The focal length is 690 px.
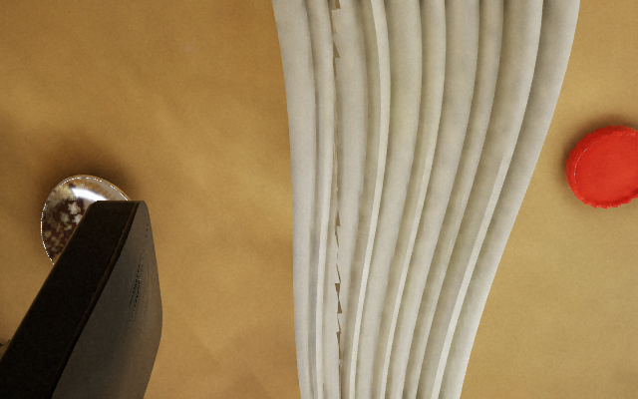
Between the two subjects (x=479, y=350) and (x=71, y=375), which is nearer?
(x=71, y=375)

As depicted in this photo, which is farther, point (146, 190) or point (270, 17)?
point (146, 190)

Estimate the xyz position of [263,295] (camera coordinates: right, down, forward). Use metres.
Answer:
(-0.023, 0.040, 0.286)

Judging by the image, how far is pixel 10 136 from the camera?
9.91 inches

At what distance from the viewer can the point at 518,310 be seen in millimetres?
290

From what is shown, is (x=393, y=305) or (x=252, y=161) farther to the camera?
(x=252, y=161)

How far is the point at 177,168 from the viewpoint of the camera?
0.258 meters

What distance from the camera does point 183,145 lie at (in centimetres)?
25.4

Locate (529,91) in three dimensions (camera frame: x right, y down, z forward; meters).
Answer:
(0.021, -0.011, 0.068)

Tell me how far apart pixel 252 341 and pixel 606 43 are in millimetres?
182

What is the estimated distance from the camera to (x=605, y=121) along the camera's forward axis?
250mm

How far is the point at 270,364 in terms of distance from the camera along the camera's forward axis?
304 mm

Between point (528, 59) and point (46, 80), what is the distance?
213 millimetres

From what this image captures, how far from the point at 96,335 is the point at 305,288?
24mm

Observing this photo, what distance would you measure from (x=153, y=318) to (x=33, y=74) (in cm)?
18.0

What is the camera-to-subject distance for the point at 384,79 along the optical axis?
67 millimetres

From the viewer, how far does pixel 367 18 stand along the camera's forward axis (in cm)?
6.4
